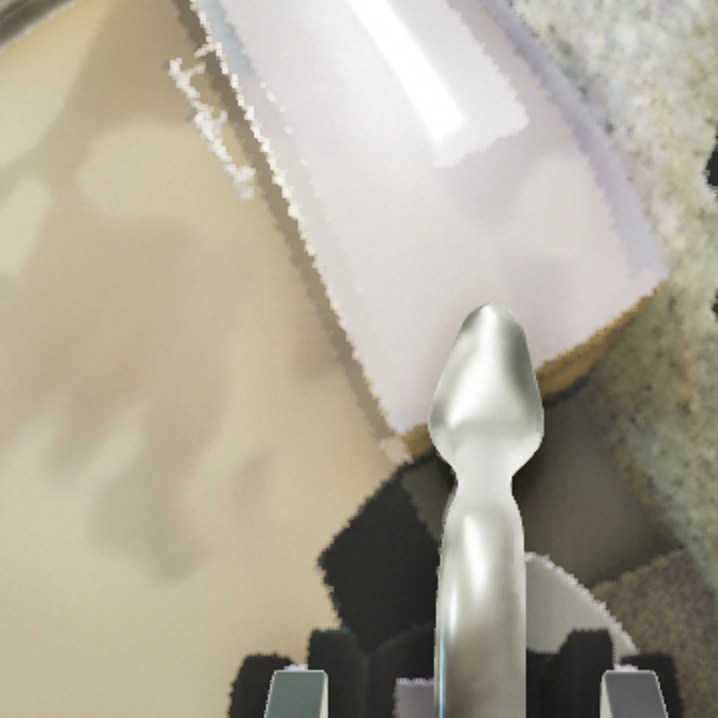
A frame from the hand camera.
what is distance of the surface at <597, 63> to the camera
about 20.9 cm
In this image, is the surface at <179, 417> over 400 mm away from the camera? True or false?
false
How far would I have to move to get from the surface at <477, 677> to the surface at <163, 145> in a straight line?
about 9.9 cm
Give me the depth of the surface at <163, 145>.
about 21.3 cm
